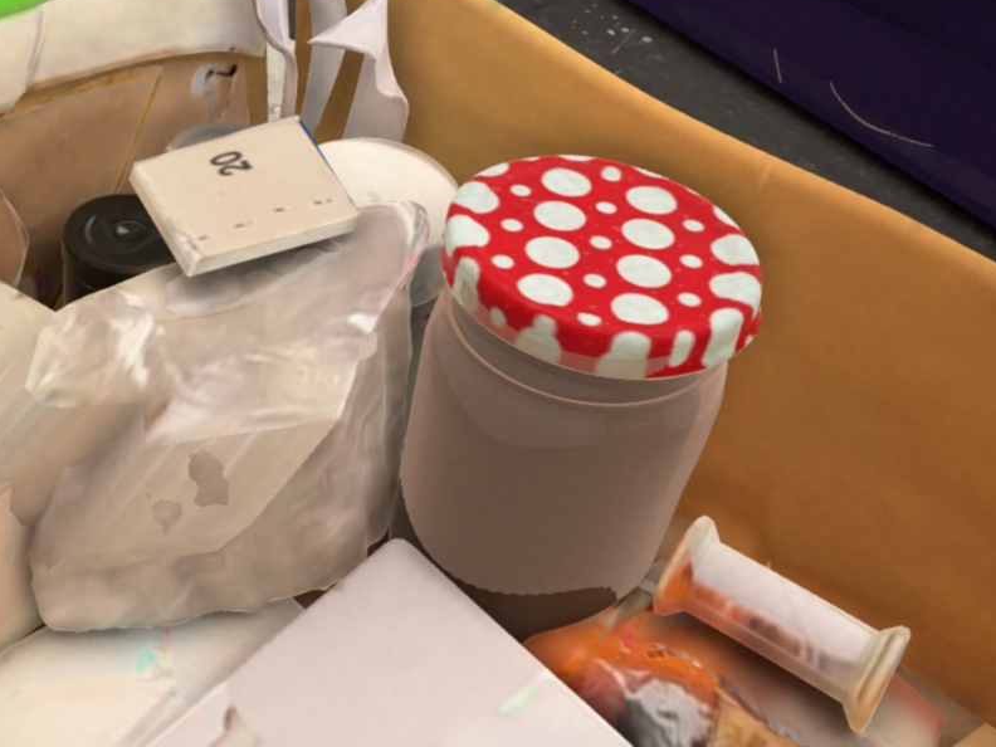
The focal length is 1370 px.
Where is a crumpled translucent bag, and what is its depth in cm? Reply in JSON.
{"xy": [165, 489], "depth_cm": 26.0}
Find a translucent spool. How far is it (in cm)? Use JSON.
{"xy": [865, 655], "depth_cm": 26.6}
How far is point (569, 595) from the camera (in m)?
0.28
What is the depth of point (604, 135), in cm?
30.2
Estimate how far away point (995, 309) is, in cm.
25.6
